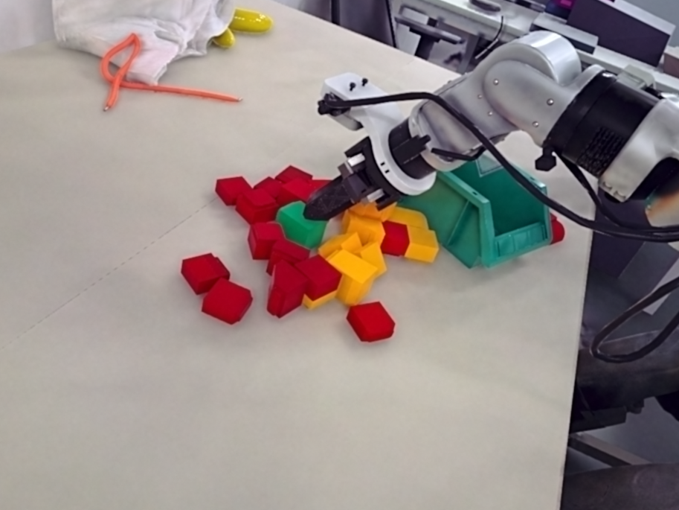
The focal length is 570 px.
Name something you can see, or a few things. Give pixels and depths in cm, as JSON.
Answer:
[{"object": "red block", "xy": [281, 303], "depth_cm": 48.1}, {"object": "yellow block", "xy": [420, 237], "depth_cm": 60.6}]

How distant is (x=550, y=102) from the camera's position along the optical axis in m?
0.36

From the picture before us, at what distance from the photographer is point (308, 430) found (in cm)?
41.3

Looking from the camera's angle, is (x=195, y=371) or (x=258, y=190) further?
(x=258, y=190)

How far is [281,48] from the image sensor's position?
101.8 cm

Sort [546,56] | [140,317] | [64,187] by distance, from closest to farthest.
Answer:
[546,56] < [140,317] < [64,187]

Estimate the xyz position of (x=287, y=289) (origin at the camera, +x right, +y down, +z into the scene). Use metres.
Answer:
(-0.044, 0.029, 0.475)

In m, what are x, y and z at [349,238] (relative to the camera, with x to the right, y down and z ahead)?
(0.010, -0.016, 0.559)

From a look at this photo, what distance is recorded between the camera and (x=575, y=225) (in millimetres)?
776

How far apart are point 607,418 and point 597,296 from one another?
1403 millimetres

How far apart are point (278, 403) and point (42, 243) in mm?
251

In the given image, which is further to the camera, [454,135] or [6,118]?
[6,118]

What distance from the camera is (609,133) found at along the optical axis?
13.74 inches

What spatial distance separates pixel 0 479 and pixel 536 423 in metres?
0.39

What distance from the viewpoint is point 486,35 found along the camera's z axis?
6.239 ft

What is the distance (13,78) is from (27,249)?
1.097 feet

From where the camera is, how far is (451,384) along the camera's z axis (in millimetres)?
487

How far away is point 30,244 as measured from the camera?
0.48 metres
